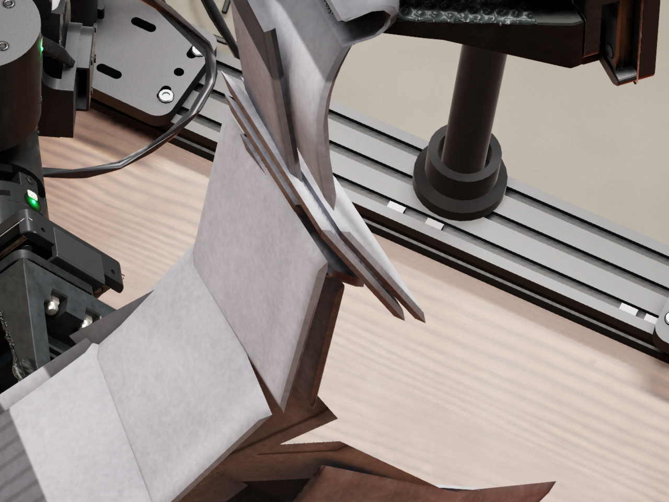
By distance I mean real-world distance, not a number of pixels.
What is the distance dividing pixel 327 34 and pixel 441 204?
64.2 centimetres

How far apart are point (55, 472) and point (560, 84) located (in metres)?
1.531

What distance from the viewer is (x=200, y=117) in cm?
153.4

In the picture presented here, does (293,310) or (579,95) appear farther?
(579,95)

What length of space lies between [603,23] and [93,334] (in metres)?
0.285

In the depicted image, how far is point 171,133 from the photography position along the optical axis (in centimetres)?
130.3

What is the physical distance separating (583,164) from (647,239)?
3.345ft

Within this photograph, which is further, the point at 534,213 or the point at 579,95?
the point at 579,95

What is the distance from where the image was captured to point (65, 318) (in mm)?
1165

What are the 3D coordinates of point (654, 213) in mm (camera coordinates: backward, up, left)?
(-2490, 35, -301)

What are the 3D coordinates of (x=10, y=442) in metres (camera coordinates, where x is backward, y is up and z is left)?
(-1.111, -0.080, 0.136)

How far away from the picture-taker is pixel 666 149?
2534 millimetres

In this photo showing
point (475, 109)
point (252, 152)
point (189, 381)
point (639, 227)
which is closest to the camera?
point (252, 152)

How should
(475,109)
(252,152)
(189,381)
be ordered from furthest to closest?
1. (475,109)
2. (189,381)
3. (252,152)

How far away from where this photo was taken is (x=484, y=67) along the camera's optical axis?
140.2cm

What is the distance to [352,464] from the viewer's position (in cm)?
108.9

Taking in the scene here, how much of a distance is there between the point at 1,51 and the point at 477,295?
16.09 inches

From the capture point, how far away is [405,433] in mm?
1443

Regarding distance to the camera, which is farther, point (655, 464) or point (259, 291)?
point (655, 464)

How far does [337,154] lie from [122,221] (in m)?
0.130

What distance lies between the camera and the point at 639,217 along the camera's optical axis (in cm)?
248.6

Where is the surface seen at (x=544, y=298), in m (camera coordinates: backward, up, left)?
(-1.490, -0.027, -0.118)

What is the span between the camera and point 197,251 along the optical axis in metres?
1.024
